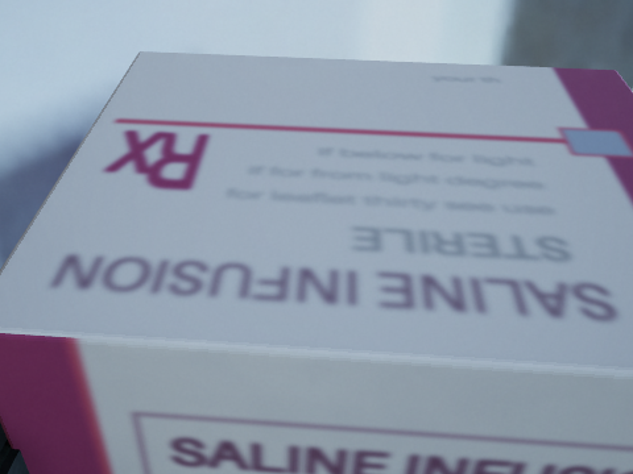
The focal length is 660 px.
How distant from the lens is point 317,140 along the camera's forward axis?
0.083 metres

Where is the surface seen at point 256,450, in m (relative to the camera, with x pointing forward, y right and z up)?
(0.064, -0.006, -0.021)

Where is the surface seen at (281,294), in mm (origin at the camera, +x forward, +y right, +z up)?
(61, -3, -5)

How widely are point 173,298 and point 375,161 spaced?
1.26 inches

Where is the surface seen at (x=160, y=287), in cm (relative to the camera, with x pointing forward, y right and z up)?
(6.1, -1.5, -0.5)

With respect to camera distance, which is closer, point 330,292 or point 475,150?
point 330,292

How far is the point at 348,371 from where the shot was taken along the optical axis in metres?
0.056

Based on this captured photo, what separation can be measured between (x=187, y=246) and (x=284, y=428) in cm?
2.0

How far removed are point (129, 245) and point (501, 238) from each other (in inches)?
1.49

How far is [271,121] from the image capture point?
0.284 feet

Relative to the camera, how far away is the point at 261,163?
78mm

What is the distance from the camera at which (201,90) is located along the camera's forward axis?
9.3cm

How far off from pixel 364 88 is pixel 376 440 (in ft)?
0.172

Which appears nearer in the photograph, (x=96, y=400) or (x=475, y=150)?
(x=96, y=400)

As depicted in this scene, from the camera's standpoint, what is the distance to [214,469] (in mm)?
66

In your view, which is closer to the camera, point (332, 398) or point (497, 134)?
point (332, 398)

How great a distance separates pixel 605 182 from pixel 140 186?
0.054 meters

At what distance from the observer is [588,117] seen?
0.296 feet

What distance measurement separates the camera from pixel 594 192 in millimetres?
76

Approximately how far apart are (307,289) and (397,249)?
0.011 m

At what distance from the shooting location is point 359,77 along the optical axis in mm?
98
